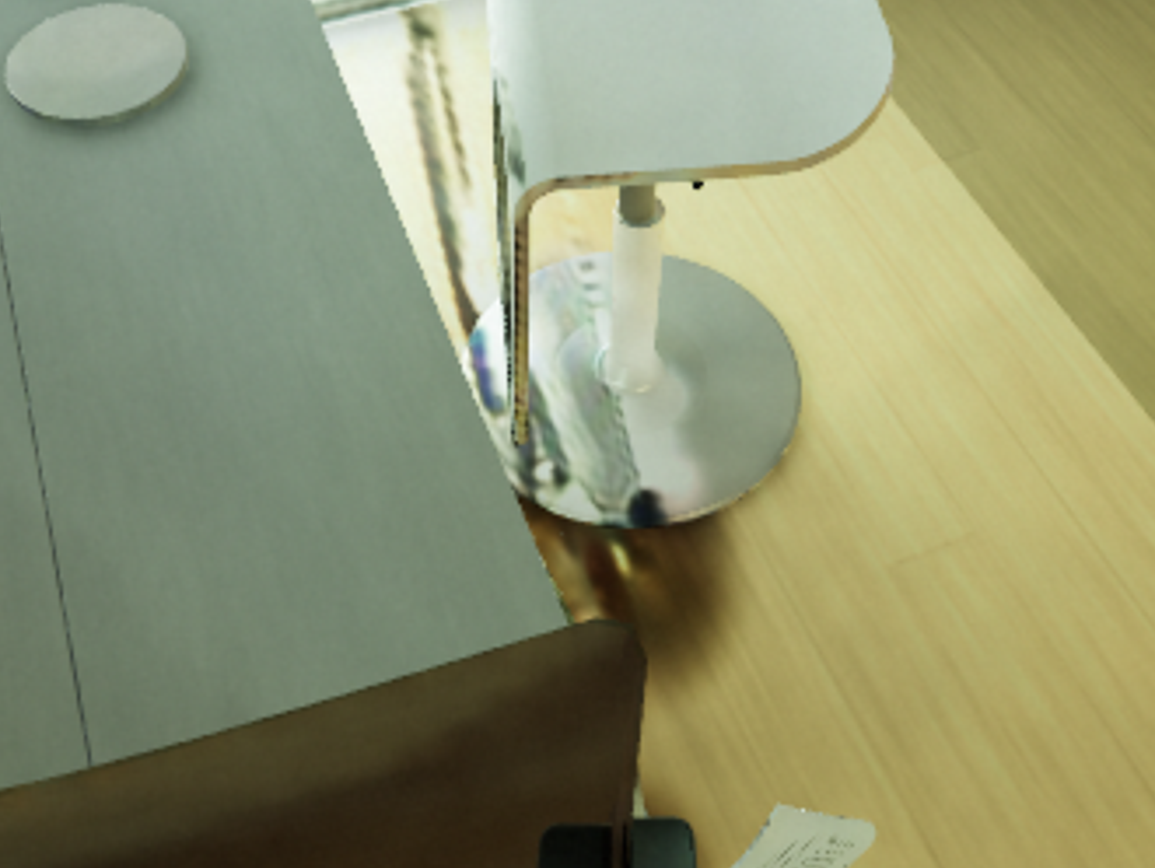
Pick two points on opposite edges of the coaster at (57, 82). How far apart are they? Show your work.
True span ≈ 11.8 cm
Opposite edges: (7, 64), (189, 64)
Apparent span = 189 - 7 = 182 px
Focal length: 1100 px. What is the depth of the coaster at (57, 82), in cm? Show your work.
Depth = focal length * true span / apparent span = 1100 * 11.8 / 182 = 71.3 cm
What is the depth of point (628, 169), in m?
1.00
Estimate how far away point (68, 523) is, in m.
0.56
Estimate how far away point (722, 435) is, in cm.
153.5
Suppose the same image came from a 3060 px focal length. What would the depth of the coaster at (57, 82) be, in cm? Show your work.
Depth = focal length * true span / apparent span = 3060 * 11.8 / 182 = 198.4 cm
